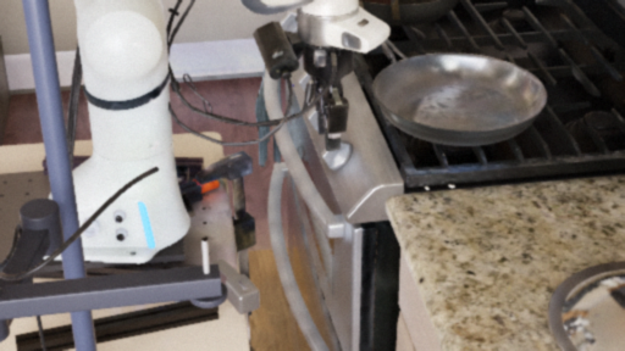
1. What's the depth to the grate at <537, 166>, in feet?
5.1
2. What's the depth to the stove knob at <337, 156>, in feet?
5.3
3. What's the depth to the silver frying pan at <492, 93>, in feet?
5.7
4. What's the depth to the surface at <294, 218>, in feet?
7.2
